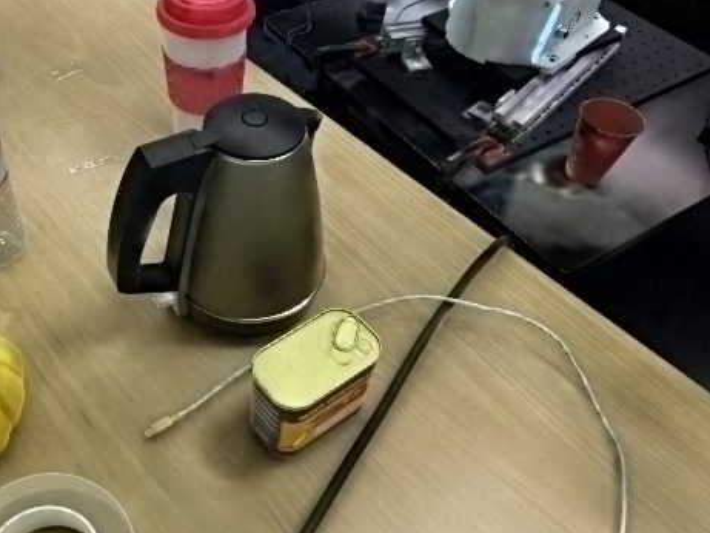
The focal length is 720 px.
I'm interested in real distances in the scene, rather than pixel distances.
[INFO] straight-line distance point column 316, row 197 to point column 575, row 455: 28.7 cm
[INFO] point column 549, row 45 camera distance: 98.9 cm
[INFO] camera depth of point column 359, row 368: 53.8 cm
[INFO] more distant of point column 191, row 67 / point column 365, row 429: Point column 191, row 67
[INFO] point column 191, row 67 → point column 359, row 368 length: 34.7 cm
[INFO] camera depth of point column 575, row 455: 61.4 cm
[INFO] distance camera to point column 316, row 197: 58.6 cm
